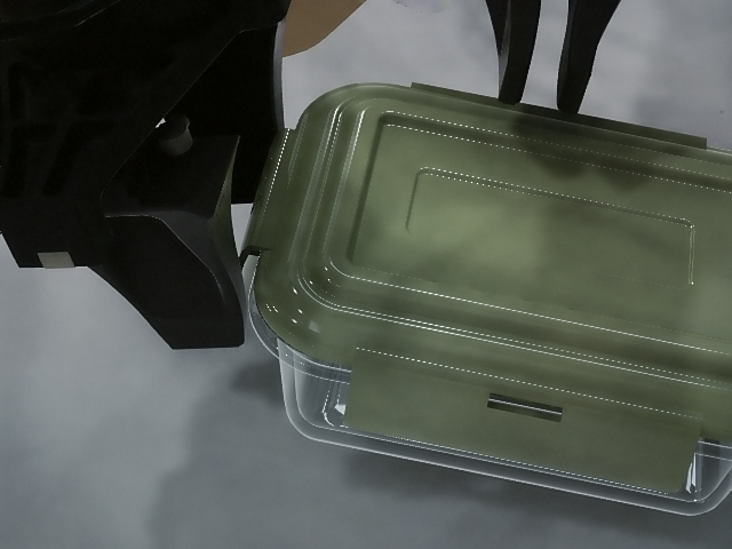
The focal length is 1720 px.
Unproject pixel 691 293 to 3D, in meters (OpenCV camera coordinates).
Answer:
(0.081, 0.005, 0.427)

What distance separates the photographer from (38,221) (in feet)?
1.170

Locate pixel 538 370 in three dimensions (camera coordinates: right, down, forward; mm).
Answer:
(41, 23, 408)

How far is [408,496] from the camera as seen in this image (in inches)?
17.61

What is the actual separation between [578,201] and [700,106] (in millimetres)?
142

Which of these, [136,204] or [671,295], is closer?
[136,204]

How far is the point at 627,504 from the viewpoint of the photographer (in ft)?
1.489

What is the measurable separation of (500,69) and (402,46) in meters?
0.120

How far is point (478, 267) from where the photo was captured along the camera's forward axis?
42.4 cm

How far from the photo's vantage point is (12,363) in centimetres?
46.2

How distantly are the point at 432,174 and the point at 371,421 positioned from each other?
0.230 ft

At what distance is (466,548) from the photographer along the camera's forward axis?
0.438 m

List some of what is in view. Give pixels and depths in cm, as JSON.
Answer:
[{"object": "green lid", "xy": [416, 236], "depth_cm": 42.9}]

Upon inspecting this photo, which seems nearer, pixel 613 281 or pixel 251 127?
pixel 613 281

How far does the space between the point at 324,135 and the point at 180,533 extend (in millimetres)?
110

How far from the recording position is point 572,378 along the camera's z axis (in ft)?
1.337

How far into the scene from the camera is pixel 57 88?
387mm

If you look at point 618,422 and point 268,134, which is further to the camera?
point 268,134
